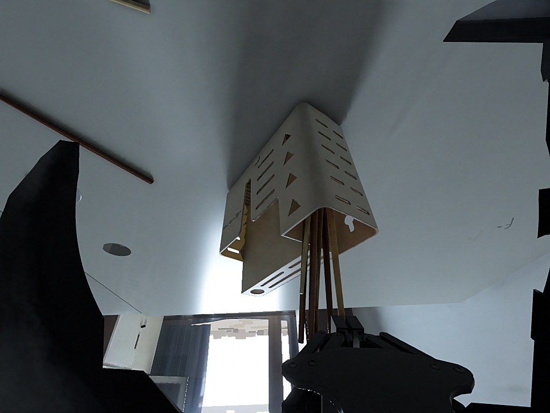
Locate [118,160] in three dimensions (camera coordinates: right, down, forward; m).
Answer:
(-0.228, -0.067, 0.360)

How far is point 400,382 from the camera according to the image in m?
0.11

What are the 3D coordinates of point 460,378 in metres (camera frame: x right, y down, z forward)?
(0.085, 0.079, 0.112)

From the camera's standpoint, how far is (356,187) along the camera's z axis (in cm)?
24.5

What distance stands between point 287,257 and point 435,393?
0.600 ft

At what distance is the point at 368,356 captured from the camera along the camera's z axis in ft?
0.42

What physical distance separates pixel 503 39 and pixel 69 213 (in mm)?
25

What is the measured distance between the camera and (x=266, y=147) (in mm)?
338

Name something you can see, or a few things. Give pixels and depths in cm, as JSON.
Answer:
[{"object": "golden tan chopstick", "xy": [335, 253], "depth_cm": 21.8}, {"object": "cream utensil holder", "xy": [287, 196], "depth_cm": 24.0}, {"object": "brown chopstick", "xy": [30, 114], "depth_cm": 29.5}]

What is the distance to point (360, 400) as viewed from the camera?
0.326 feet

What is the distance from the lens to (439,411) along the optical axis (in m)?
0.09

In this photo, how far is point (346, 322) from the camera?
0.18 meters

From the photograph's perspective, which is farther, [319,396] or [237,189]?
[237,189]

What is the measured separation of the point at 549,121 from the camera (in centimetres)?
1.2

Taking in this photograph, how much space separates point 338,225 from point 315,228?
0.161 feet

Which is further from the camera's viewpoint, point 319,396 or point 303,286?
point 303,286

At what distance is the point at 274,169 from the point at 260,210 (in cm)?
5.2

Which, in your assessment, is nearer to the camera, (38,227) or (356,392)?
(38,227)
